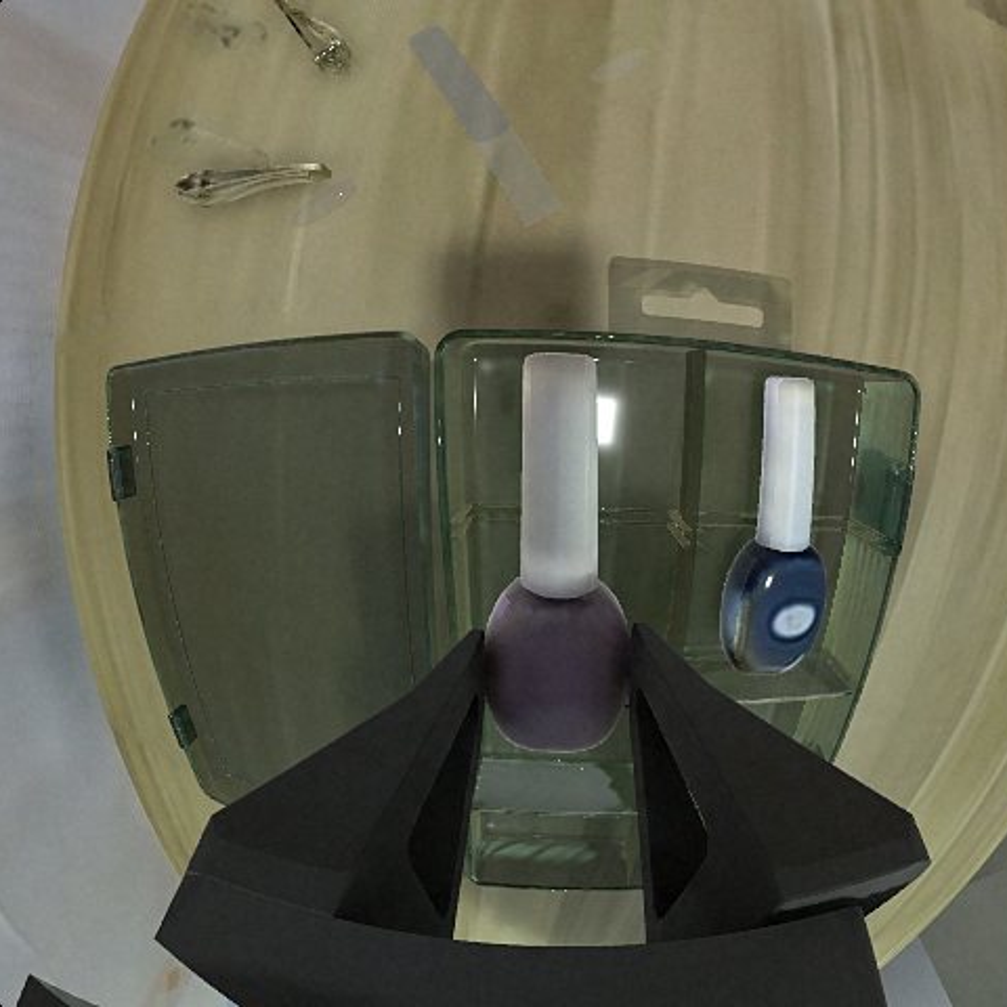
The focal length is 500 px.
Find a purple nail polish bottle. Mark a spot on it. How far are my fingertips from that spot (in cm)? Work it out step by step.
Where the fingertips would meet: at (557, 646), depth ≈ 11.2 cm
Purple nail polish bottle: at (542, 651), depth ≈ 10.0 cm
Forward = object depth - fingertip depth = 10.0 - 11.2 = -1.2 cm
Right of the fingertips ≈ -0.4 cm
Down from the fingertips ≈ -0.3 cm
Distance = √(forward² + right² + down²) = √((-1.2)² + (-0.4)² + (-0.3)²) = 1.3 cm
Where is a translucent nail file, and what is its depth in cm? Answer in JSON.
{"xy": [489, 137], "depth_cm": 12.1}
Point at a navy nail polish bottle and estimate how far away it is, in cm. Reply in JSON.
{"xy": [773, 598], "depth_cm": 13.0}
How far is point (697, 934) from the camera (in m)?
0.047
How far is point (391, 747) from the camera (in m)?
0.060
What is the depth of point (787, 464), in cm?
12.4
